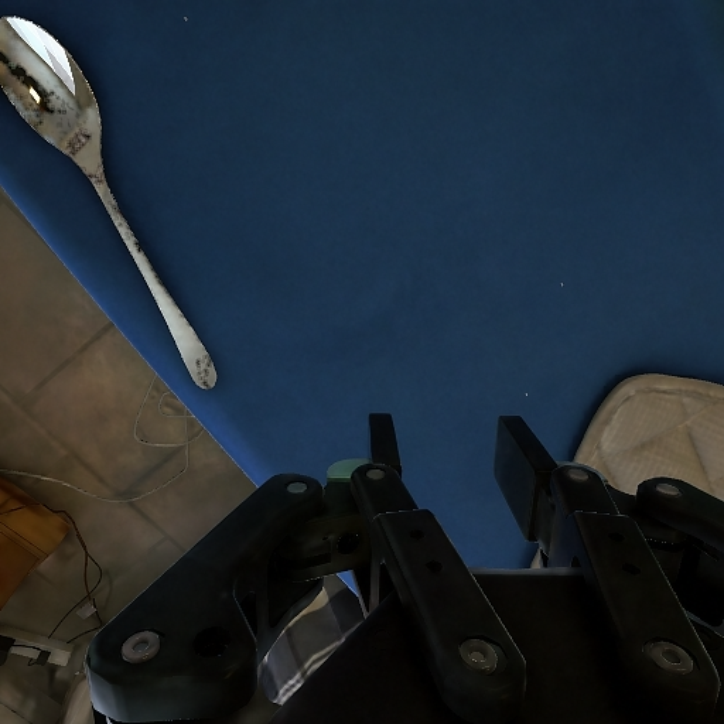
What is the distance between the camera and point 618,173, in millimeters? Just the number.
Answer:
282
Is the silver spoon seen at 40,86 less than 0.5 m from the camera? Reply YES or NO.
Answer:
YES
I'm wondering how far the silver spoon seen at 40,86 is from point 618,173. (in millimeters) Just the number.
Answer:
280
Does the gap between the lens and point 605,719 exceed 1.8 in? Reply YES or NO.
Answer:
YES
